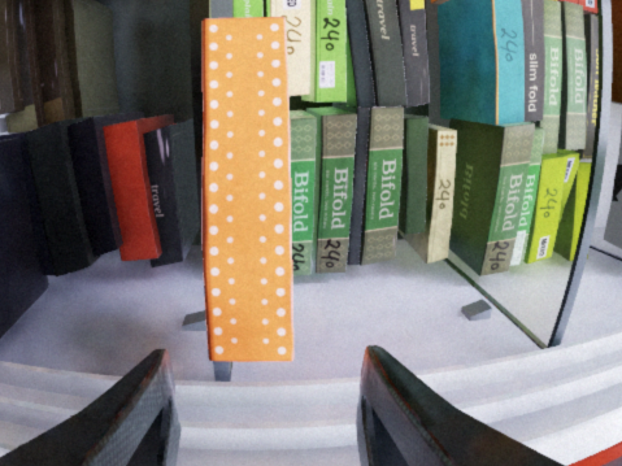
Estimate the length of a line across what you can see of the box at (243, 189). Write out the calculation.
True size ≈ 2.8 cm
Edge pixels: (202, 190), (290, 189)
Size in the image = sqrt((290 - 202)^2 + (190 - 189)^2) = 88 px
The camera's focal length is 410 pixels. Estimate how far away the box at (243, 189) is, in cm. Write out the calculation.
Depth = focal length * true size / size in the image = 410 * 2.8 / 88 = 13.0 cm
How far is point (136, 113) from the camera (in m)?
0.38
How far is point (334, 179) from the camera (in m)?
0.31
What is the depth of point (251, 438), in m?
0.15
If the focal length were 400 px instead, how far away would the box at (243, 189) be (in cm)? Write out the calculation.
Depth = focal length * true size / size in the image = 400 * 2.8 / 88 = 12.7 cm
